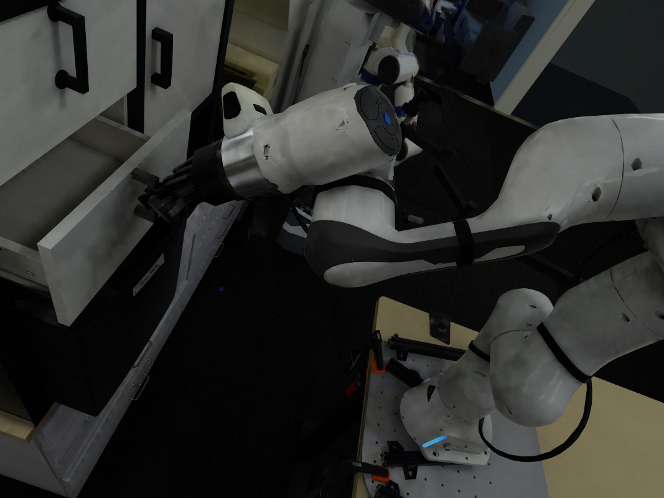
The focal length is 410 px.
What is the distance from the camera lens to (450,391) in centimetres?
80.5

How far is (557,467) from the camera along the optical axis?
104.6 centimetres

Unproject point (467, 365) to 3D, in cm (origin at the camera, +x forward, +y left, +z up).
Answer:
(78.3, -25.4, -22.1)

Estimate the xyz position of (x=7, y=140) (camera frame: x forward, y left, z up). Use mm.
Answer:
(414, 347, 116)

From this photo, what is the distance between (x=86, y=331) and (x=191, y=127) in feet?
2.243

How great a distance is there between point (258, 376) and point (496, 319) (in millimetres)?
1382

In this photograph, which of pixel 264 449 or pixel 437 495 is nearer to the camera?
pixel 437 495

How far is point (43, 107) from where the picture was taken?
44.8 centimetres

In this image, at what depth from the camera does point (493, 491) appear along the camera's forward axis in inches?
36.80

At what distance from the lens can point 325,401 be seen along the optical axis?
1.917 meters

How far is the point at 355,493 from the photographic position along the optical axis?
846mm

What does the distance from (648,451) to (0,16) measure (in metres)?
1.631

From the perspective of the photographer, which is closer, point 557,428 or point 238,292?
point 557,428

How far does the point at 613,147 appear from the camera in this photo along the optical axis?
0.396m

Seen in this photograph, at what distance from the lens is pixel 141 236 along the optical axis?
2.115ft

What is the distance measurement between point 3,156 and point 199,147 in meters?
0.722

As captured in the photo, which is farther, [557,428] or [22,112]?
[557,428]
